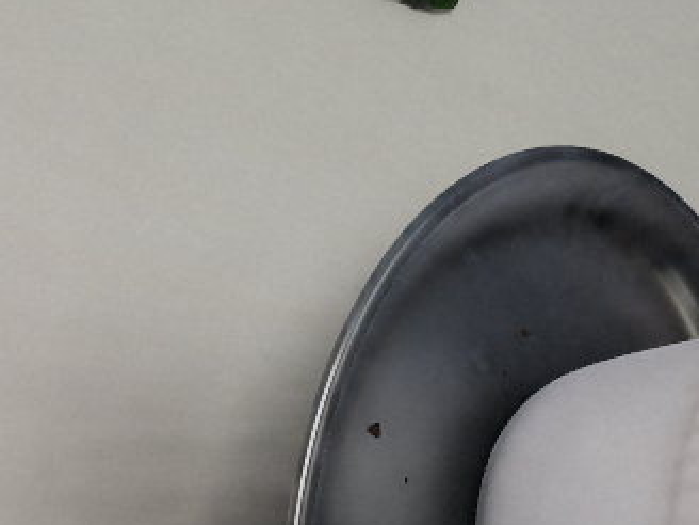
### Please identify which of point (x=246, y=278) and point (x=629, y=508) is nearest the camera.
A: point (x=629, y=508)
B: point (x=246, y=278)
A: point (x=629, y=508)

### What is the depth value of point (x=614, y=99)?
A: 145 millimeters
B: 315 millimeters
B: 315 millimeters

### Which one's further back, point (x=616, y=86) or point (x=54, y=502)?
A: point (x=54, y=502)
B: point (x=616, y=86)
B: point (x=616, y=86)

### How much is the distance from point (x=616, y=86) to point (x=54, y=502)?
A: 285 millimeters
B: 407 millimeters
A: 285 millimeters

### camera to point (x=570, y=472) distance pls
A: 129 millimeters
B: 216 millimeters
A: 129 millimeters

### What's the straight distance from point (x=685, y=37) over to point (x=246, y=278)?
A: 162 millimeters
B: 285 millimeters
B: 285 millimeters

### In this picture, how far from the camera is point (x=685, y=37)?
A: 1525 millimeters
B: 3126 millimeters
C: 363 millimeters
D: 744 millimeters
C: 363 millimeters

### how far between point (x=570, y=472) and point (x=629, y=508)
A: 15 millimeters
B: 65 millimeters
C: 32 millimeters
A: 15 millimeters

